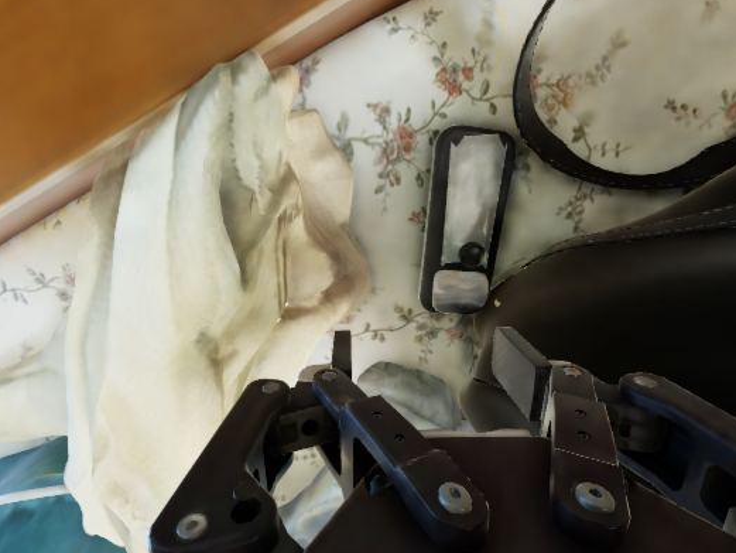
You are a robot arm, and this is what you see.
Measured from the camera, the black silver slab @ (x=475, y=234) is 28.2 centimetres away.
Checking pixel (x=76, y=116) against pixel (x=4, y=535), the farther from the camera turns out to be pixel (x=4, y=535).
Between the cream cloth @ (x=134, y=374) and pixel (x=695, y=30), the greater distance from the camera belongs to pixel (x=695, y=30).
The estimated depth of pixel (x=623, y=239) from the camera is 23.4 centimetres.
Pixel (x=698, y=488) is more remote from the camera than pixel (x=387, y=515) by 2.7 centimetres.
